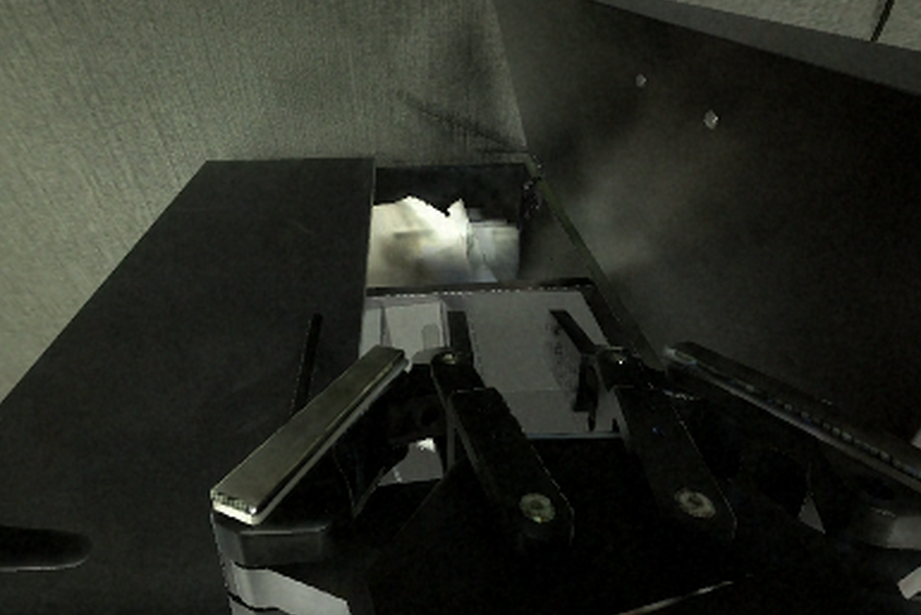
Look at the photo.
1. Along the gripper's axis, how far is point x=580, y=123 ahead of the jaws (cm)?
30.2cm
2. Euclidean distance, fingertips → point x=123, y=396 (cm)?
37.7cm
3. Point x=580, y=123 left of the gripper?
No
